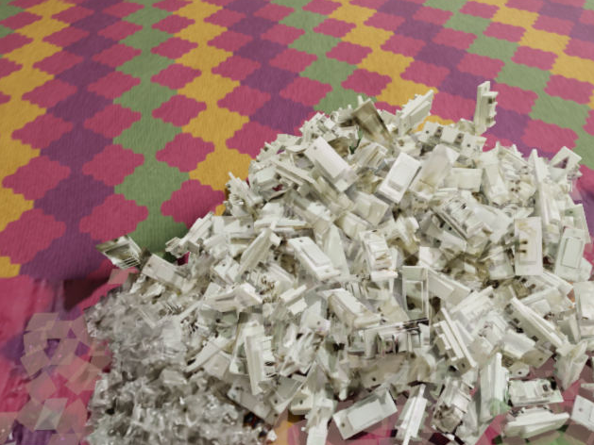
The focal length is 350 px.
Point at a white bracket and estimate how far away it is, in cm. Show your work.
Position in the image: (490, 169)
Opposite edges: (479, 155), (500, 204)
Size in pixels = √((500 − 479)² + (204 − 155)²) = 53 px
Physical size ≈ 5.5 cm
Depth = focal length × physical size / size in pixels = 350 × 5.5 / 53 = 36.3 cm
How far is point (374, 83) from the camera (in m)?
0.635
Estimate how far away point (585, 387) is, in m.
0.332
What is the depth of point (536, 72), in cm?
64.8
